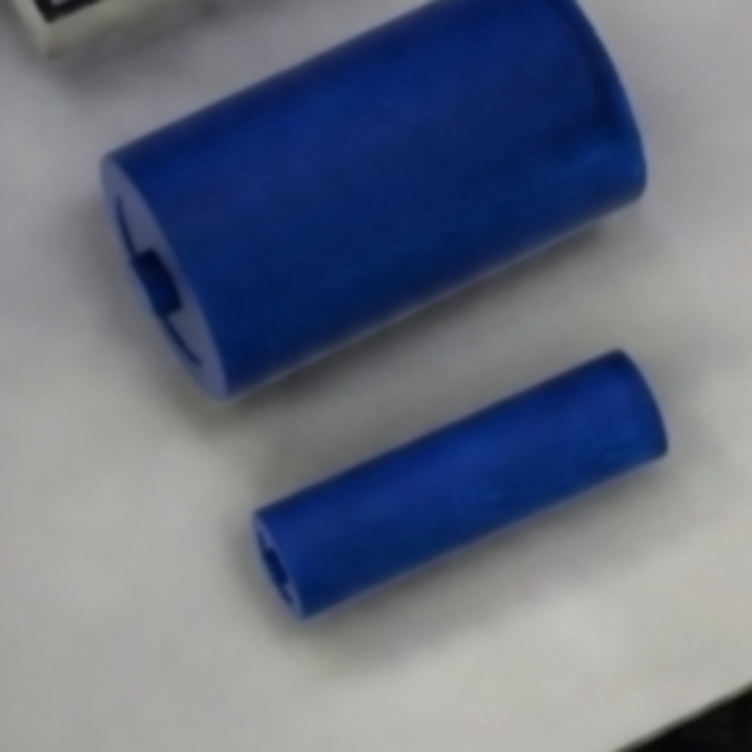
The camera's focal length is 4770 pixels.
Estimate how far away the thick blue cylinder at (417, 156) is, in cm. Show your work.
Real span ≈ 6.3 cm
Edge pixels: (136, 292), (613, 62)
Apparent span = √((613 − 136)² + (292 − 62)²) = 530 px
Distance from the camera = focal length × real span ÷ apparent span = 4770 × 6.3 ÷ 530 = 56.7 cm
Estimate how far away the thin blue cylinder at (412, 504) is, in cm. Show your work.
Real span ≈ 5.2 cm
Edge pixels: (265, 572), (653, 394)
Apparent span = √((653 − 265)² + (572 − 394)²) = 427 px
Distance from the camera = focal length × real span ÷ apparent span = 4770 × 5.2 ÷ 427 = 58.1 cm
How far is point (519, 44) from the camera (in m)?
0.573
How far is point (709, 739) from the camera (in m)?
0.592
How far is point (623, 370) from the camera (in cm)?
58.3
